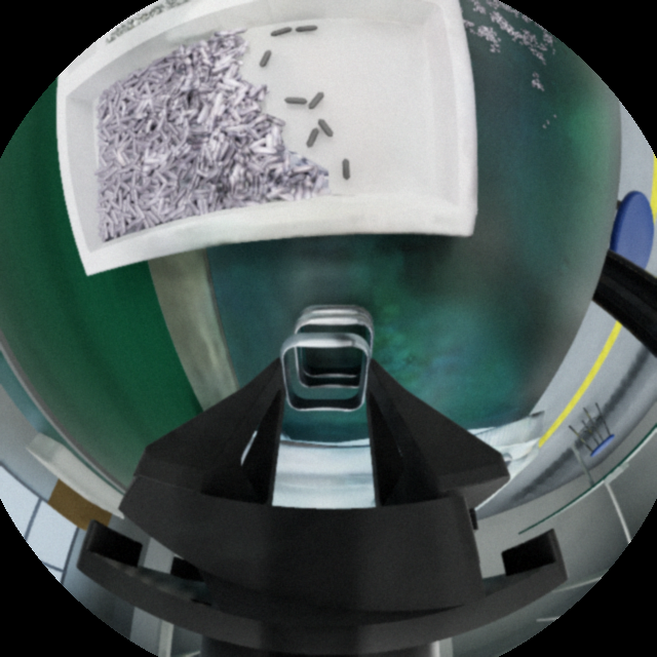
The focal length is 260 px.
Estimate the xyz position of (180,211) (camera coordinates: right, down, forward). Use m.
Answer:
(-0.062, -0.048, 0.086)

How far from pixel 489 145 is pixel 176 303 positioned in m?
0.18

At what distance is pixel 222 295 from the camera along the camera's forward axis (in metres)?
0.13

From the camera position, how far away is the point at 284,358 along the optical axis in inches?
4.13

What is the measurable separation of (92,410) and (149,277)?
26.0cm

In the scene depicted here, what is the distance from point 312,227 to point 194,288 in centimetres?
7.7

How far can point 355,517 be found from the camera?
0.115 feet

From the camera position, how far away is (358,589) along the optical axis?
0.03 m

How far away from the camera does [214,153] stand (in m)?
0.08

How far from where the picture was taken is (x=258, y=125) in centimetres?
7.4

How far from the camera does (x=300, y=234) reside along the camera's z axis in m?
0.09

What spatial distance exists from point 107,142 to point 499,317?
0.24 m

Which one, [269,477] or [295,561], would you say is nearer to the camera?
[295,561]

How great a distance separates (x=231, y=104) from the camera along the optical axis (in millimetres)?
68

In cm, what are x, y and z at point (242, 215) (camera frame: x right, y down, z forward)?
(-3.1, -4.1, 8.3)

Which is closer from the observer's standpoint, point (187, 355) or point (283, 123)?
point (283, 123)

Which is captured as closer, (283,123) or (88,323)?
(283,123)
